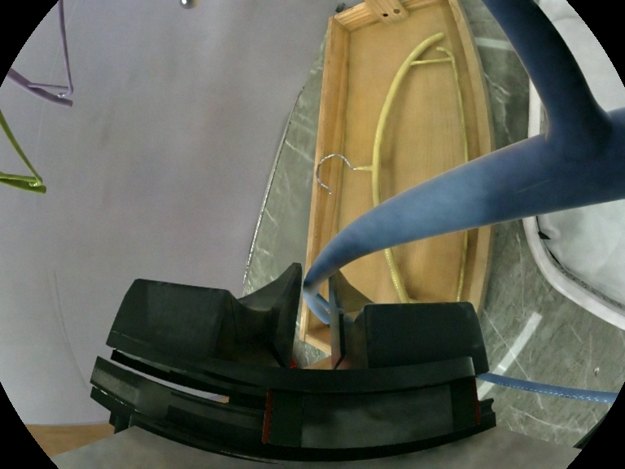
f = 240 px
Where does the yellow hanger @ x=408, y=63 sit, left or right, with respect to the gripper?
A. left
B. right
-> B.
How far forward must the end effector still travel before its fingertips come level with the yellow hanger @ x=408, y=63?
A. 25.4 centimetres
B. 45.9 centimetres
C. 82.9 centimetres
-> A.
